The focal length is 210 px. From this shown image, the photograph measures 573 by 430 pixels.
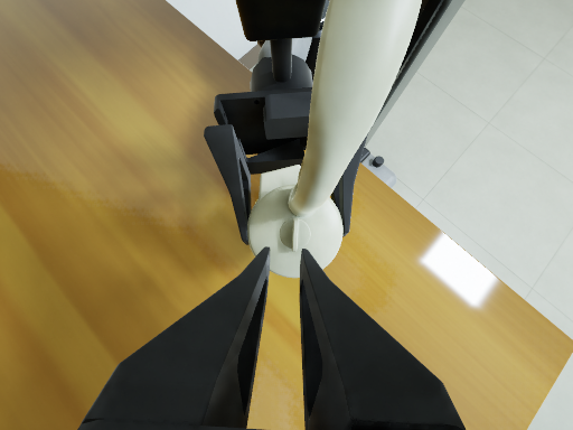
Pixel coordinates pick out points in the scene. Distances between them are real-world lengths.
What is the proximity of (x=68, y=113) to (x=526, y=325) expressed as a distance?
2.056 ft

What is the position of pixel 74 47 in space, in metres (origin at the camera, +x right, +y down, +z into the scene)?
(-0.318, -0.251, 0.319)

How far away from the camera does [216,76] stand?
0.308 m

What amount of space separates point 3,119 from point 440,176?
1.409 metres

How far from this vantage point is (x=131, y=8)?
33.7 centimetres

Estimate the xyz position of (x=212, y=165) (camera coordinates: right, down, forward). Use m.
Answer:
(-0.097, -0.065, 0.278)

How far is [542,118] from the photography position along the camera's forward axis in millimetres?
1157

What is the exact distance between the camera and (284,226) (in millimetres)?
137

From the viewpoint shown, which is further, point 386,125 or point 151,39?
point 386,125

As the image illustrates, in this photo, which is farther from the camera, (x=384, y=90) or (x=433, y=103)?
(x=433, y=103)

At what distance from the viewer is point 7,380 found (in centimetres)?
22.3

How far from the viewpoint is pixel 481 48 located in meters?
1.260

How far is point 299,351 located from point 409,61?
0.499 meters

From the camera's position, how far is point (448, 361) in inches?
8.97

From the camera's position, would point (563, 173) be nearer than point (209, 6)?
No

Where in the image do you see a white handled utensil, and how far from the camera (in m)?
[345,74], 0.055 m

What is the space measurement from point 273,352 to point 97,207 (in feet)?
0.894

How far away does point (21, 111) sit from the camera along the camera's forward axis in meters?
0.295
